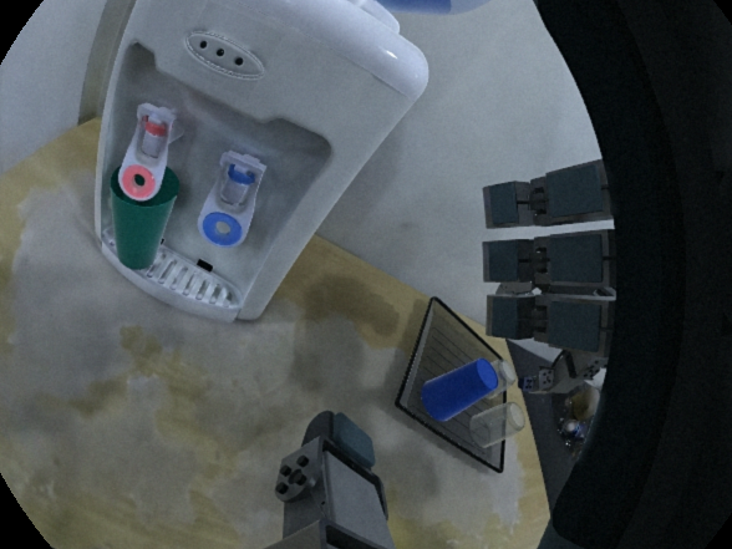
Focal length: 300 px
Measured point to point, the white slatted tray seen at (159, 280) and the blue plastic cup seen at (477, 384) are 0.457 m apart.
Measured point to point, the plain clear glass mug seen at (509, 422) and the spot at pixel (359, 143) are 0.469 m apart.
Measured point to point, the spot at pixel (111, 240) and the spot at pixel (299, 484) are 0.385 m apart.
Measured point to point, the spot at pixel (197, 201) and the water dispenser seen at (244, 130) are 0.122 m apart.
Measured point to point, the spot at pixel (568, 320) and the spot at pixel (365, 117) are 0.189 m apart.
